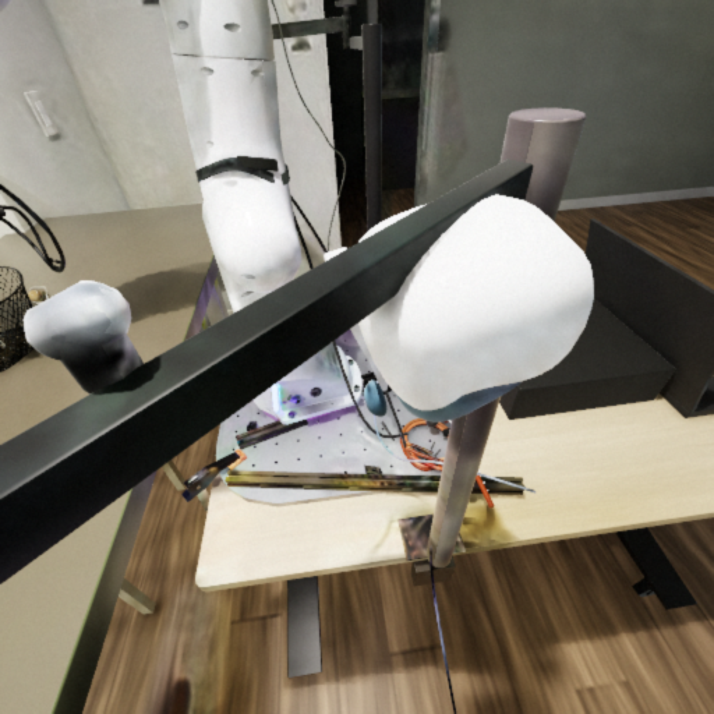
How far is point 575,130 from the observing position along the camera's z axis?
17.0cm

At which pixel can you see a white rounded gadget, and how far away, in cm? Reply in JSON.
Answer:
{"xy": [434, 339], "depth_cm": 13.2}

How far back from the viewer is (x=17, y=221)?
1064mm

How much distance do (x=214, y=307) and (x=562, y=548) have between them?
57.40 inches

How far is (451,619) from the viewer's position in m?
1.082

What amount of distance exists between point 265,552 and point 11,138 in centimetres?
137.7

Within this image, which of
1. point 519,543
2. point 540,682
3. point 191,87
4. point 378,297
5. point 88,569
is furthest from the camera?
point 540,682

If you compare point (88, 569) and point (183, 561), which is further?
point (183, 561)

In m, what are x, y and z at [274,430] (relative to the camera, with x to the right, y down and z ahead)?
(-0.153, 0.135, 0.679)

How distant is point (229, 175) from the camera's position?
16.85 inches

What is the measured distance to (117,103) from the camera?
4.816 feet

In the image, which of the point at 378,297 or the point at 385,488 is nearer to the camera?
the point at 378,297

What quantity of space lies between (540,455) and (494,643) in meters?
0.742

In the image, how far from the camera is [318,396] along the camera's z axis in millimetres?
702

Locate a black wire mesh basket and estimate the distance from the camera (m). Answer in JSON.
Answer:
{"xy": [9, 360], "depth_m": 0.606}

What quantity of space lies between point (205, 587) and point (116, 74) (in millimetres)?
1808

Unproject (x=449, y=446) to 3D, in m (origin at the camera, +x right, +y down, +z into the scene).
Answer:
(0.088, 0.086, 0.352)

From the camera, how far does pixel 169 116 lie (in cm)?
151.4

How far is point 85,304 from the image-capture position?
73 mm
